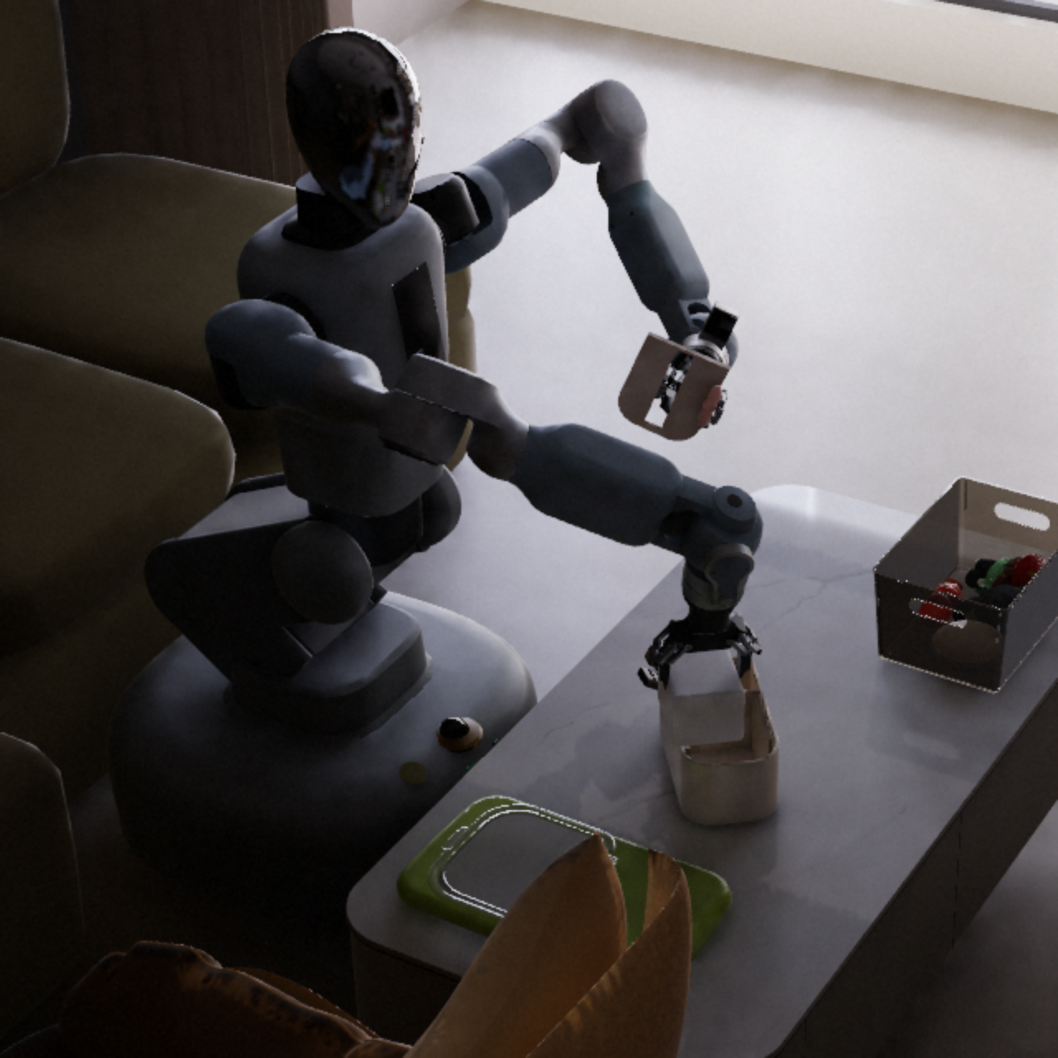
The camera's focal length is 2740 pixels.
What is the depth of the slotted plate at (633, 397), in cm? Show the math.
Physical span ≈ 12.1 cm
Edges: (629, 372), (715, 409)
Span in the image = √((715 - 629)² + (409 - 372)²) = 94 px
Depth = focal length × physical span / span in the image = 2740 × 12.1 / 94 = 352.7 cm
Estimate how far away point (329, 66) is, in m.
3.273
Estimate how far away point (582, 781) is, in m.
3.503
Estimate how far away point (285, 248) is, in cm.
340.4
